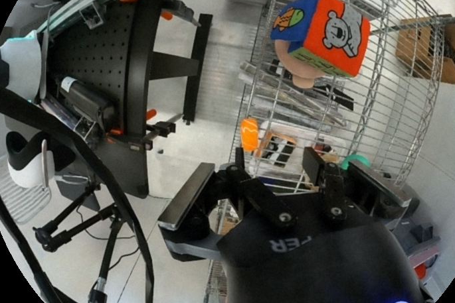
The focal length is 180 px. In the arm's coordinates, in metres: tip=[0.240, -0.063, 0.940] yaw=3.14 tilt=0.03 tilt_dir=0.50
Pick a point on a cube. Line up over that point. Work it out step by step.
Cube: pixel (325, 18)
Where the gripper would land: (249, 86)
Gap right in the picture ≈ 0.060 m
Gap up in the picture ≈ 0.145 m
Picture right, in the arm's axes = (cos(yaw), sin(yaw)) = (cos(3.14), sin(3.14)) = (-1.000, 0.002)
Picture up, in the arm's axes = (-sin(yaw), cos(yaw)) = (-0.002, -1.000)
Move = gap right × picture right + gap up × picture up = 0.060 × (-1.000, 0.002) + 0.145 × (-0.002, -1.000) = (-0.060, -0.145) m
New position = tip + move = (0.240, -0.063) + (-0.060, -0.145) = (0.180, -0.208) m
Distance to move = √((-0.060)² + (-0.145)²) = 0.157 m
Lined up already (within 0.02 m)? 0.157 ≥ 0.02, so no
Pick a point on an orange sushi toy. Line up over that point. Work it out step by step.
Orange sushi toy: pixel (247, 136)
Where the gripper would land: (249, 86)
Gap right in the picture ≈ -0.023 m
Gap up in the picture ≈ -0.031 m
Picture right, in the arm's axes = (cos(yaw), sin(yaw)) = (cos(3.14), sin(3.14)) = (-1.000, 0.002)
Picture up, in the arm's axes = (-sin(yaw), cos(yaw)) = (-0.002, -1.000)
Move = gap right × picture right + gap up × picture up = -0.023 × (-1.000, 0.002) + (-0.031) × (-0.002, -1.000) = (0.023, 0.031) m
New position = tip + move = (0.240, -0.063) + (0.023, 0.031) = (0.263, -0.032) m
Distance to move = √(0.023² + 0.031²) = 0.039 m
Lined up already (within 0.02 m)? 0.039 ≥ 0.02, so no
